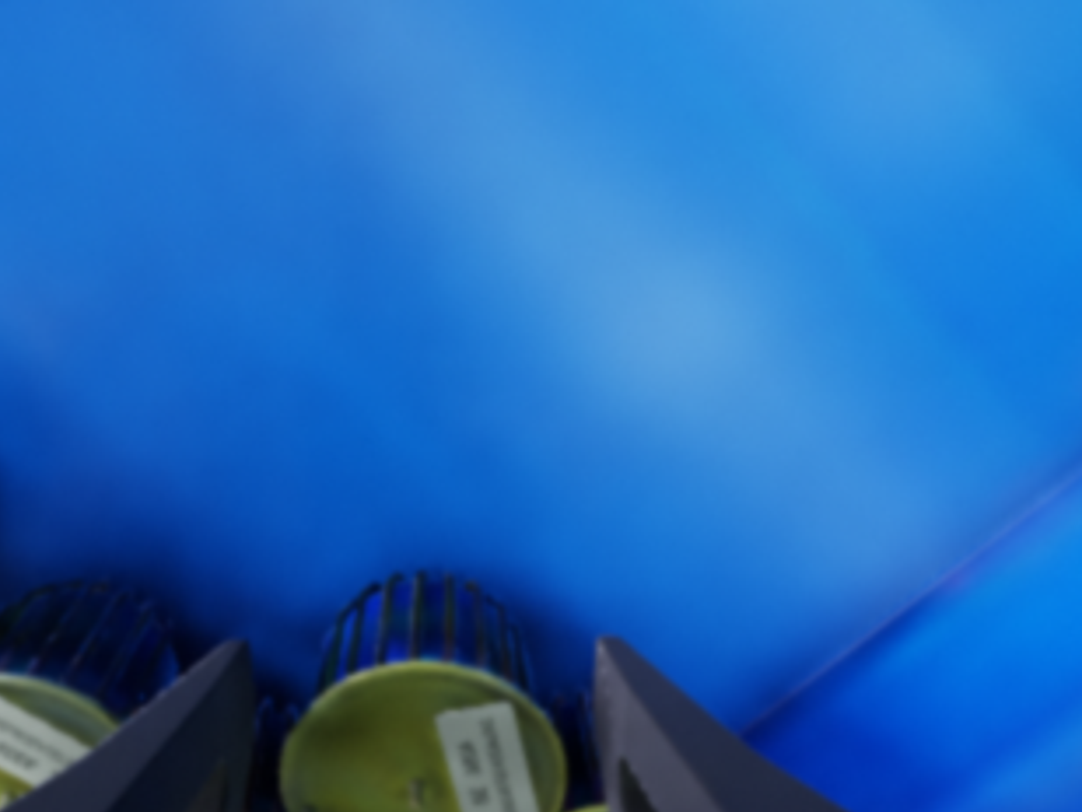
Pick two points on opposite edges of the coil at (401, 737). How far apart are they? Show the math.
True size ≈ 3.3 cm
Endpoints: (280, 779), (532, 692)
Size in the image = √((532 - 280)² + (779 - 692)²) = 267 px
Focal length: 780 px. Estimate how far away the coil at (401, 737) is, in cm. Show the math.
Distance from the camera = focal length · true size / size in the image = 780 · 3.3 / 267 = 9.6 cm
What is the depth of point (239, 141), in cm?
10.0
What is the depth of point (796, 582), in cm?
12.1
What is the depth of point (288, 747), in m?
0.096
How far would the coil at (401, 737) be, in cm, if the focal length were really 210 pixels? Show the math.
Distance from the camera = focal length · true size / size in the image = 210 · 3.3 / 267 = 2.6 cm
